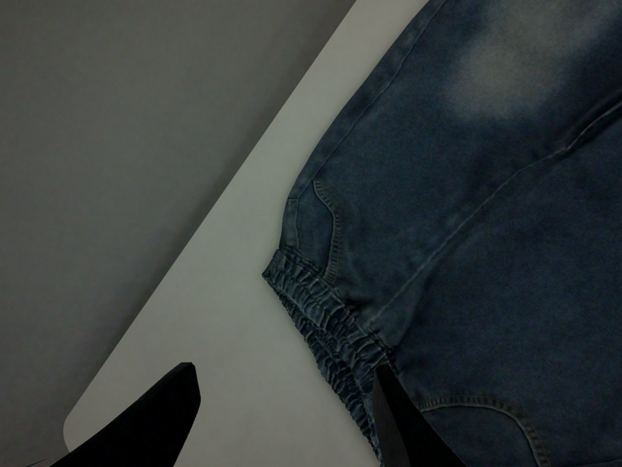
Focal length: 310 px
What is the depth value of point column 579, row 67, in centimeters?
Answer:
24.8
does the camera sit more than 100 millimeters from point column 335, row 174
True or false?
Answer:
true
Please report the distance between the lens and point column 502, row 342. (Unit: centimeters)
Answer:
24.3
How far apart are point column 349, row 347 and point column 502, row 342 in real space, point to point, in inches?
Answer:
4.9
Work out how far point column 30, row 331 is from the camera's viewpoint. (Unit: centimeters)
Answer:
38.0
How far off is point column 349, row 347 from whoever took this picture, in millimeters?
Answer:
282
